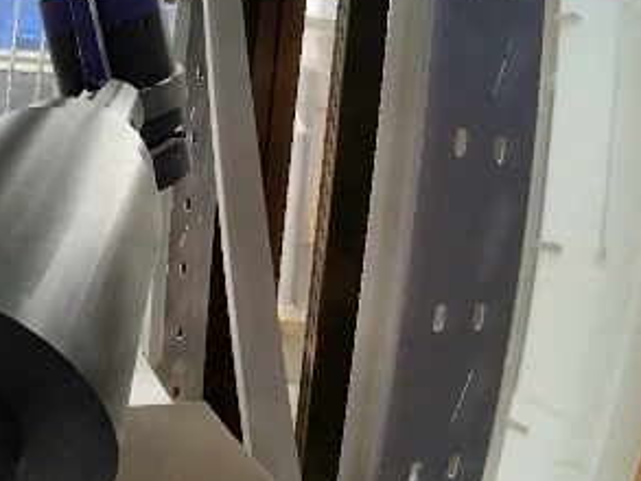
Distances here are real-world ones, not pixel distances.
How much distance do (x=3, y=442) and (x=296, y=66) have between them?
0.69 metres

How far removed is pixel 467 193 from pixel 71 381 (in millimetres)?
150

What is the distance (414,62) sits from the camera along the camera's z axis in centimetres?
20.7

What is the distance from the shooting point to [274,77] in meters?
0.74

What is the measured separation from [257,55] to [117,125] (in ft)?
1.84

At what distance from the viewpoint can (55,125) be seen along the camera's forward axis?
16.2 centimetres

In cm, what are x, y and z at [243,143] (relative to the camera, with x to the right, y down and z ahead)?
(-5.2, -6.6, 43.3)

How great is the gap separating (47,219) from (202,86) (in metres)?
0.46

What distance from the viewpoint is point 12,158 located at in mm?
140

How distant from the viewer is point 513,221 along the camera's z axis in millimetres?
227

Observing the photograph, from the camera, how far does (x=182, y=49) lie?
20.64 inches

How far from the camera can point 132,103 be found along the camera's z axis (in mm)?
262

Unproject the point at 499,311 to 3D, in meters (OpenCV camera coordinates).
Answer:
(0.066, 0.026, 0.231)

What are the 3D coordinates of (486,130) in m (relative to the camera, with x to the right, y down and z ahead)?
(0.057, -0.038, 0.215)

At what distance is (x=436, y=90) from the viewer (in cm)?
20.4

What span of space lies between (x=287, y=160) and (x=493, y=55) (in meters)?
0.56

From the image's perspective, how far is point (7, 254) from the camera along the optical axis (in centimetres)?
11.0
